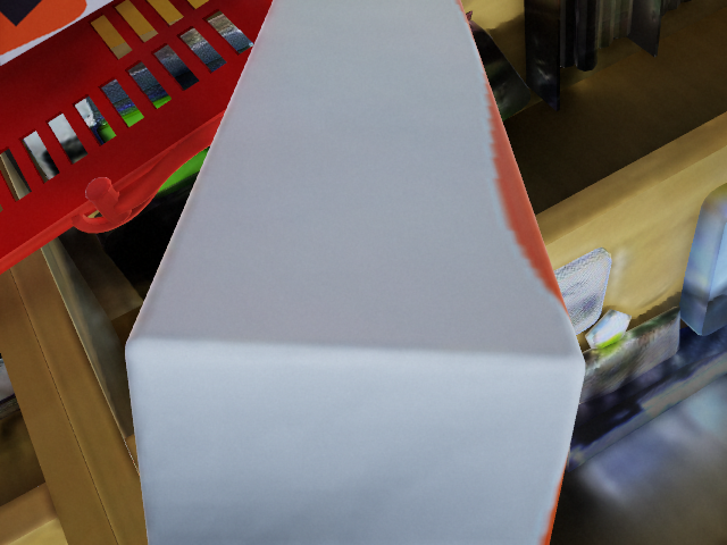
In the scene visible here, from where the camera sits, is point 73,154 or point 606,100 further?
point 606,100

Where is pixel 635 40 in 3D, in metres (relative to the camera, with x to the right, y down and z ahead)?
(0.323, -0.276, 1.041)

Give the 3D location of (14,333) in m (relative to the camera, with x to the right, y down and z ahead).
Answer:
(-0.231, 0.040, 0.580)

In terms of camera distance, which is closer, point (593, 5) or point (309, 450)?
point (309, 450)

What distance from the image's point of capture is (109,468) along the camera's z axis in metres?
0.508

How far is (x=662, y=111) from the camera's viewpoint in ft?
3.376

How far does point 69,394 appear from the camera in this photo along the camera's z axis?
1.784 ft

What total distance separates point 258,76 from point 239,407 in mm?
65

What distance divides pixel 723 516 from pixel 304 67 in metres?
0.717

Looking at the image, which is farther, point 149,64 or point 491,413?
point 149,64

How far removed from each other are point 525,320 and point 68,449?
0.497m

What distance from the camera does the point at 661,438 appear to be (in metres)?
0.779

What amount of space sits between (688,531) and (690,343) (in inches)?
6.22

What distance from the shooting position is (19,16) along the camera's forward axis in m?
0.459

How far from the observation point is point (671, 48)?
109.5 centimetres

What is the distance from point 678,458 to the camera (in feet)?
2.511

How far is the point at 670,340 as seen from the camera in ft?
2.362
